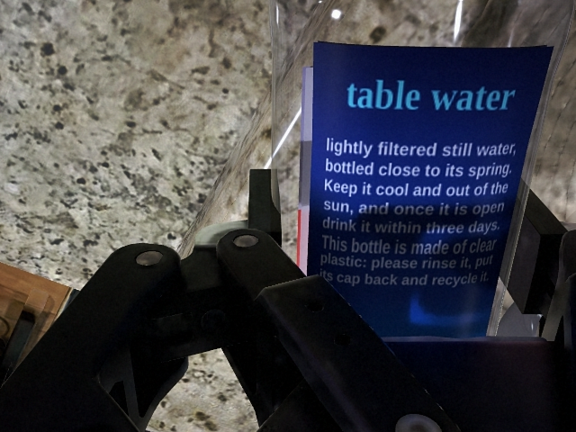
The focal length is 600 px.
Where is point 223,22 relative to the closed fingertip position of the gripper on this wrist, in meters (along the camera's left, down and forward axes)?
(0.065, -0.115, 0.204)

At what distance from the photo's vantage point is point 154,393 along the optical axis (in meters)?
0.112

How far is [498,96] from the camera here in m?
0.112

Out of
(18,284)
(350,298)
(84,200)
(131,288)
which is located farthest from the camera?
(18,284)

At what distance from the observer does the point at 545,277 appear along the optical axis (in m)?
0.131

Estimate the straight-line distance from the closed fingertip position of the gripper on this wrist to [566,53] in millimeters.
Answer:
171

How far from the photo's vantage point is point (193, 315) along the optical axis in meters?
0.115

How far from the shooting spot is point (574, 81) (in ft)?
0.948

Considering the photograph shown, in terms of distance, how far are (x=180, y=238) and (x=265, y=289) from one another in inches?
14.04

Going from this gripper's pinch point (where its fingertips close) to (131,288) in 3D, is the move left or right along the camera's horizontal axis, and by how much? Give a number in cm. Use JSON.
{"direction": "left", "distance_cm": 5.2}

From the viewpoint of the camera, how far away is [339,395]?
7.6 cm

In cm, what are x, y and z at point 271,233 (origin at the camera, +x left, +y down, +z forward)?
(0.4, 0.4, 12.6)

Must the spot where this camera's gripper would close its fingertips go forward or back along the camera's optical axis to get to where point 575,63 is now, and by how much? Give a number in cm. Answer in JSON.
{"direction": "forward", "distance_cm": 11.7}

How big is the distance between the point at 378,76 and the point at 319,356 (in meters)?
0.054

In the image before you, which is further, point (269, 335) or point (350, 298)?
point (350, 298)

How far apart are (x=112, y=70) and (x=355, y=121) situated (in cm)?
30.3

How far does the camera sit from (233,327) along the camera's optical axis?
0.393 ft

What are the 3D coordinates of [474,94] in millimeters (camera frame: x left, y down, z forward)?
(-35, -23, 111)

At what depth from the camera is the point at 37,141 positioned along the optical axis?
397 mm

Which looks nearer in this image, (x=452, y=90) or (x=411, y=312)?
(x=452, y=90)

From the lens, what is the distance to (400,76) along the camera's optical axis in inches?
4.29

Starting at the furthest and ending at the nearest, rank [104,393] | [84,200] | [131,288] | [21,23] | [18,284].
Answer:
[18,284] → [84,200] → [21,23] → [131,288] → [104,393]

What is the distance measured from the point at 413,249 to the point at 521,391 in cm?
4.5

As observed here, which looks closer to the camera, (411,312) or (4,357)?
(411,312)

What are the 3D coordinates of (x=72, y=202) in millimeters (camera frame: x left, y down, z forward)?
(152, -10, 421)

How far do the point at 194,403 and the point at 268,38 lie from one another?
0.235 meters
